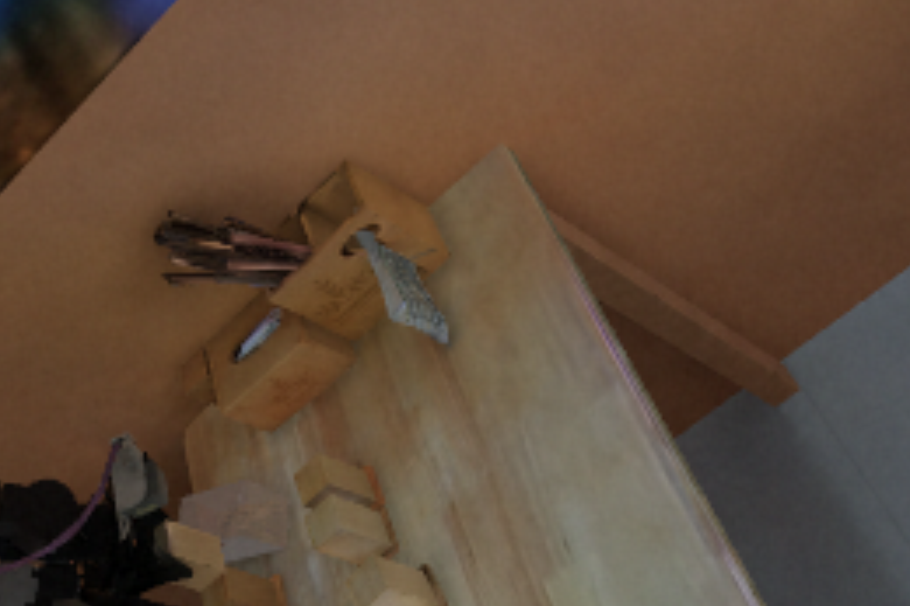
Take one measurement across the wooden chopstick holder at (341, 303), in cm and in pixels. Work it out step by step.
True size ≈ 19.0 cm
Edge pixels: (292, 311), (407, 196)
Apparent size = √((407 − 292)² + (311 − 196)²) = 163 px
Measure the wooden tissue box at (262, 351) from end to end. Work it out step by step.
True size ≈ 14.2 cm
Edge pixels: (232, 319), (309, 402)
Apparent size = √((309 − 232)² + (402 − 319)²) = 113 px
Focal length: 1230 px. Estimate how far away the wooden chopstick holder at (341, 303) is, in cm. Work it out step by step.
Distance = focal length × true size / apparent size = 1230 × 19.0 / 163 = 143.4 cm
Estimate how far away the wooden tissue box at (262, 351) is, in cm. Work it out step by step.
Distance = focal length × true size / apparent size = 1230 × 14.2 / 113 = 154.6 cm
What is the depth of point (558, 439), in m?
1.219
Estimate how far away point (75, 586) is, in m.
1.491
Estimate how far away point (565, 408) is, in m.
1.229
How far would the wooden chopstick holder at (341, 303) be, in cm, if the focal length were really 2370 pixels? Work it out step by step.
Distance = focal length × true size / apparent size = 2370 × 19.0 / 163 = 276.3 cm
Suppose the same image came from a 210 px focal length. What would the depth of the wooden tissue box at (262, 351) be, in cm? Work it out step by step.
Distance = focal length × true size / apparent size = 210 × 14.2 / 113 = 26.4 cm
